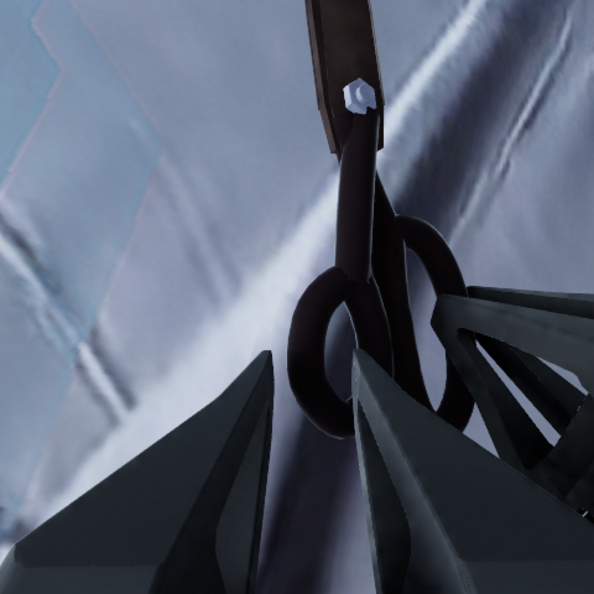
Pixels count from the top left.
Input: Along the line the hand is pointing, how far ahead of the fingertips does the black scissors seen at <354, 58> lie? Answer in a sentence.
Output: In the pointing direction, the distance still to close between the jaws and the black scissors seen at <354, 58> is 70 mm.
Input: What planar move lines the claw up with the black scissors seen at <354, 58>, no forward motion? Answer in a sentence.
Output: The planar move that aligns the end effector with the black scissors seen at <354, 58> is 15 mm right and 81 mm up.
Input: What's the camera's distance to the spot at pixel <499, 363>? Answer in a sentence.
Output: The camera sees the spot at pixel <499, 363> at a depth of 151 mm.
Input: What forward distance along the gripper's axis separates the fingertips from the spot at pixel <337, 60>? Answer in a sentence.
Output: The forward distance from the fingertips along the gripper's pointing direction to the spot at pixel <337, 60> is 68 mm.
Input: What's the fingertip-to-target distance if the target is the spot at pixel <486, 385>? Answer in a sentence.
Output: The spot at pixel <486, 385> sits 62 mm from the gripper's fingertips.
Input: what in-plane offset gets the end effector aligned with the spot at pixel <337, 60> in the wrist cam view
Answer in a sentence.
Output: The lateral and vertical move bringing the gripper in line with the spot at pixel <337, 60> is 9 mm right and 81 mm up.
Input: Looking at the image, how far left or right of the fingertips is the spot at pixel <499, 363>? Answer in a sentence.
Output: The left-right offset of the spot at pixel <499, 363> with respect to the end effector is 74 mm right.
